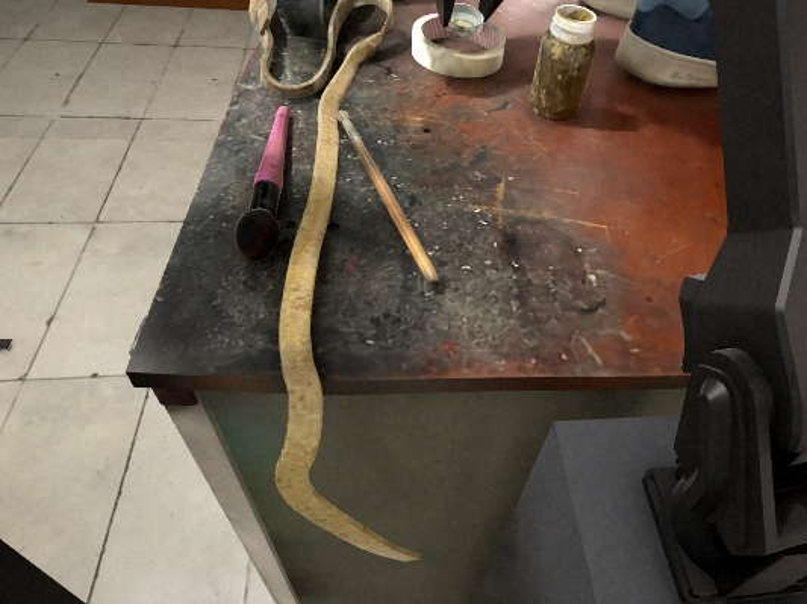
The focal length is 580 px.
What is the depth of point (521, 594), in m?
0.40
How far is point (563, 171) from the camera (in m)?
0.49
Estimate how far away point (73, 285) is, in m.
1.71
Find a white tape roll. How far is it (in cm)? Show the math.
Position in the image: (444, 59)
Endpoints: (411, 40), (504, 54)
Size in pixels = sqrt((504 - 411)^2 + (54 - 40)^2) = 94 px
Real size: about 9.1 cm
Depth = focal length * real size / size in pixels = 580 * 9.1 / 94 = 56.1 cm
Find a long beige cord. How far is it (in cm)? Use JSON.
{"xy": [291, 485], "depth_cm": 31.8}
